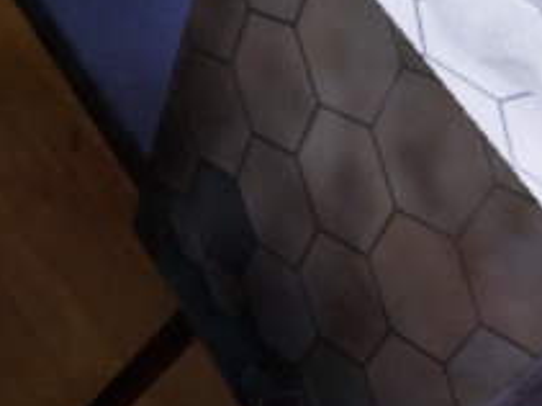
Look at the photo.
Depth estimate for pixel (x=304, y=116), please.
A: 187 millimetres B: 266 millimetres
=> A
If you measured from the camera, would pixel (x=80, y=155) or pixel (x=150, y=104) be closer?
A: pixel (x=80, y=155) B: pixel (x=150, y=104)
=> B
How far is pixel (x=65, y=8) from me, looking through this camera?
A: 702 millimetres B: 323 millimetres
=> B
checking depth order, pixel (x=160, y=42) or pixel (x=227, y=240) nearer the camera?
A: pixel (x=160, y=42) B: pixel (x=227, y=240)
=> B
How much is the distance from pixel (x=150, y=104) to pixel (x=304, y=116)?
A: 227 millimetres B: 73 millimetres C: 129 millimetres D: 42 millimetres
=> C
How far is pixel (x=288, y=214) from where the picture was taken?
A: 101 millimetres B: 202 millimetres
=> B
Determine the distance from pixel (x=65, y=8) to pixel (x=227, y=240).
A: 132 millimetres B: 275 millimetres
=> A
